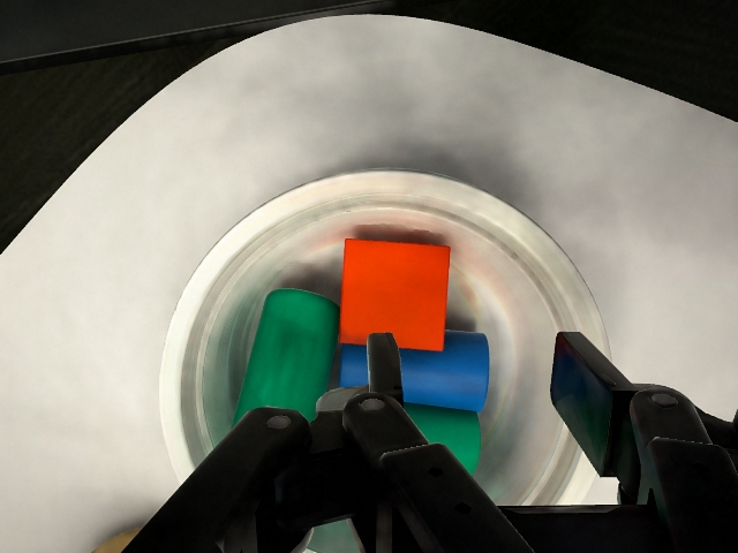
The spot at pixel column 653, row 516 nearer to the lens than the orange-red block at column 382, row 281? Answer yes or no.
Yes
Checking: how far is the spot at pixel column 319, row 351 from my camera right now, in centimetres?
Roughly 22.9 cm
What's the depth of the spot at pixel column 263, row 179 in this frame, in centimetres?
Roughly 26.1 cm
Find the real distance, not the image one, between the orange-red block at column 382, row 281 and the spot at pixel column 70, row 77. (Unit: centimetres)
Roughly 98.6 cm
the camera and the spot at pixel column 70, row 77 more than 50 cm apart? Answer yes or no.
Yes
